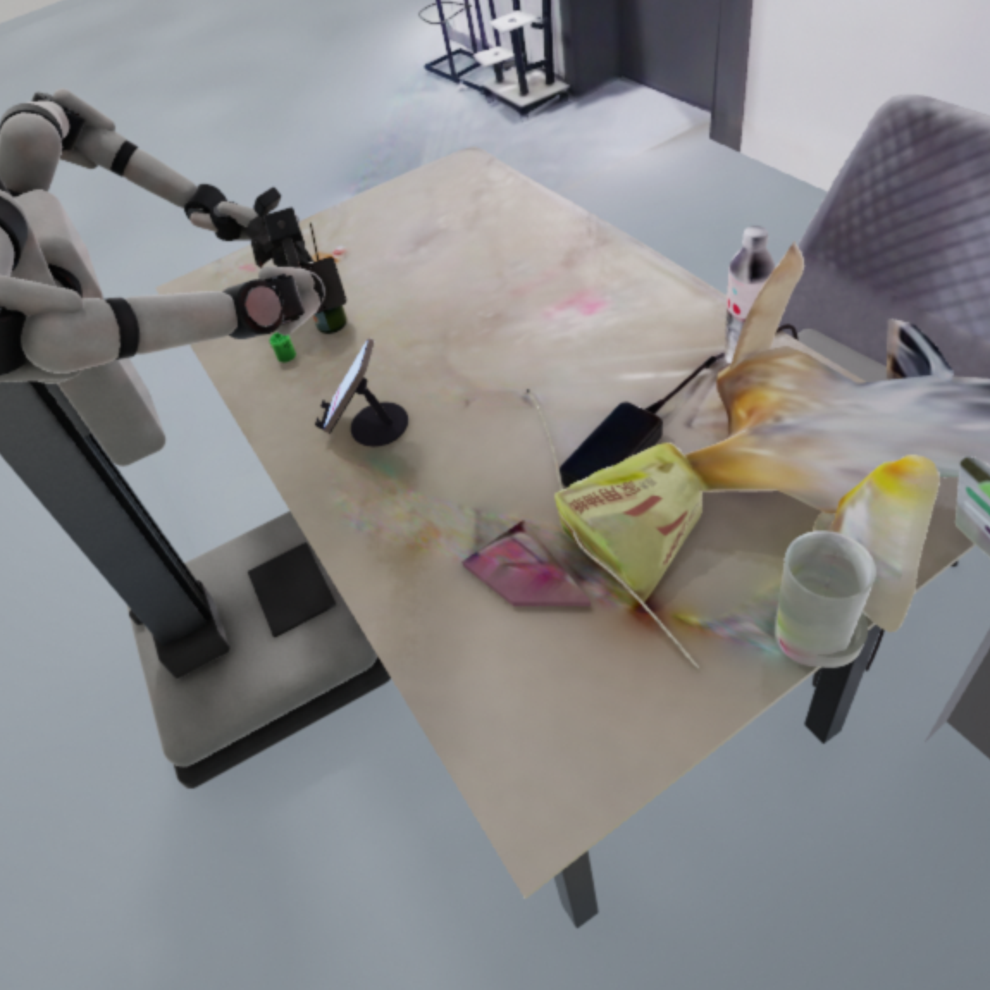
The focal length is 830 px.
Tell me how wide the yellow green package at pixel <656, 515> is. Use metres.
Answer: Roughly 0.184 m.
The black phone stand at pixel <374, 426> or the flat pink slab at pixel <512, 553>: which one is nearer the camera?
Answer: The flat pink slab.
